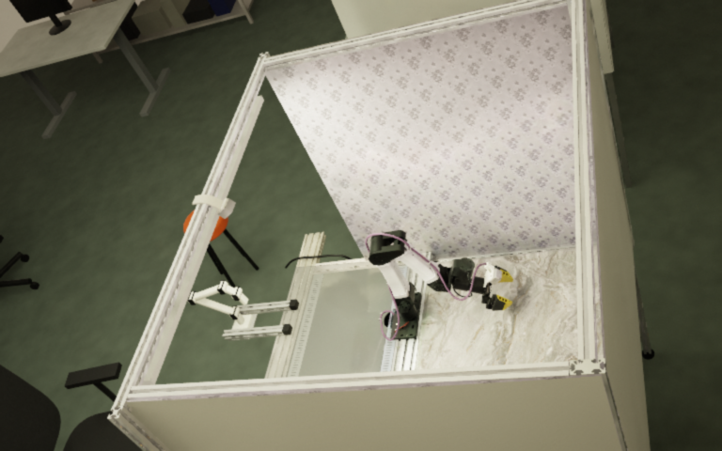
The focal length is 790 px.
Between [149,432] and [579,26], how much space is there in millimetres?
1454

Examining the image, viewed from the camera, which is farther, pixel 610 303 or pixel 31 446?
pixel 31 446

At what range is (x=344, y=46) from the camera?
240.5cm

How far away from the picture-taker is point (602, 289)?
4.841 feet

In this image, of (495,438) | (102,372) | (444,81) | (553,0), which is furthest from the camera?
(102,372)

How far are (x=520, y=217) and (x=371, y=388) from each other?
1519 mm

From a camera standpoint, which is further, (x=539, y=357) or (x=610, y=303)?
(x=539, y=357)

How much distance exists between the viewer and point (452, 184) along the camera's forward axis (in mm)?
2804

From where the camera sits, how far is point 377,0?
11.147 ft

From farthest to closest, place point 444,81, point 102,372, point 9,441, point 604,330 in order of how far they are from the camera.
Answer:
point 102,372 > point 9,441 > point 444,81 > point 604,330

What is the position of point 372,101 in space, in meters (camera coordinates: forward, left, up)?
(2.584, -0.038, 0.408)

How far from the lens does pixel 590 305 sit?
1449mm

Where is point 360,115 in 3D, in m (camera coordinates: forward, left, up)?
(2.637, 0.002, 0.369)

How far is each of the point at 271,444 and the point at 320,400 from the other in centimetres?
25.8

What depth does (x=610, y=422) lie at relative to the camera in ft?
4.761

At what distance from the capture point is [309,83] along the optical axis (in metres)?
2.572

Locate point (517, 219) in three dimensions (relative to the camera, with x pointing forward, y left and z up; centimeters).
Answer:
(288.1, -57.1, 2.2)

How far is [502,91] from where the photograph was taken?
2.472 metres

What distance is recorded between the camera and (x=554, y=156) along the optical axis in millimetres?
2631

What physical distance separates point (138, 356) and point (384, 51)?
119.7cm

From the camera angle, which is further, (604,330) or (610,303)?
(610,303)

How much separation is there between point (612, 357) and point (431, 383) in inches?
13.77

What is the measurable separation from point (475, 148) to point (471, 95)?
0.226 metres
